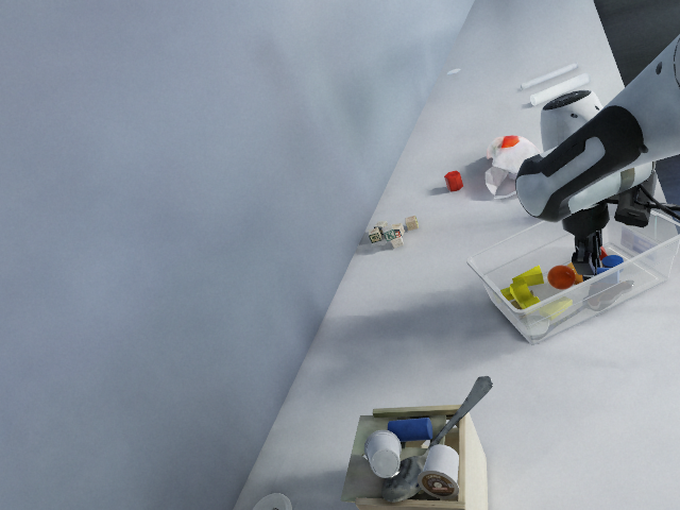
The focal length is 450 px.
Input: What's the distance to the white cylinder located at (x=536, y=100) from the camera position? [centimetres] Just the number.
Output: 161.0
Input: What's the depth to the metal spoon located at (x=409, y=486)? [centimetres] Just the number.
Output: 57.4
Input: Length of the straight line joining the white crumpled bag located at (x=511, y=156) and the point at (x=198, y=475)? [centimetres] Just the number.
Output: 107.5
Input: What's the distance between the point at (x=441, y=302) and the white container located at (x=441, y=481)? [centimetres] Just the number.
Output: 51.5
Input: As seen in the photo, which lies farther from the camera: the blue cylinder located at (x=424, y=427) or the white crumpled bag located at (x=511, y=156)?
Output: white crumpled bag
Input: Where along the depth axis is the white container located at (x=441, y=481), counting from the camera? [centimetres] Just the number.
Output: 53.4
